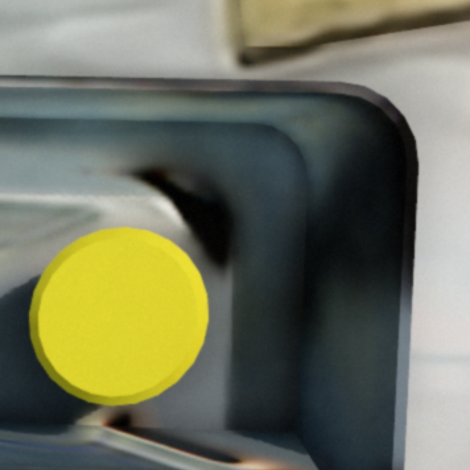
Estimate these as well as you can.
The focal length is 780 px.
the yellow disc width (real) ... 0.032 m
